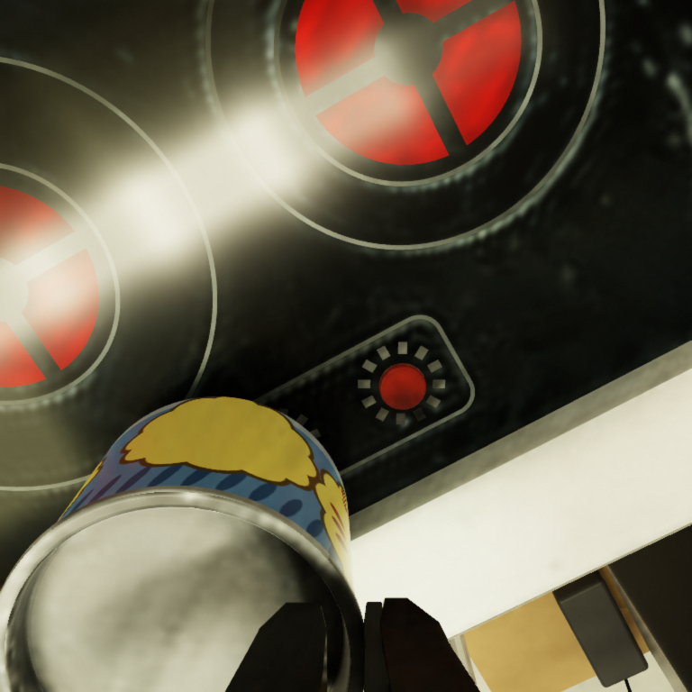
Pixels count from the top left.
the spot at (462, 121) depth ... 0.177 m.
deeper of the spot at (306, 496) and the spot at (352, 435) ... The spot at (352, 435).
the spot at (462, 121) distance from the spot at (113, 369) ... 0.105 m.
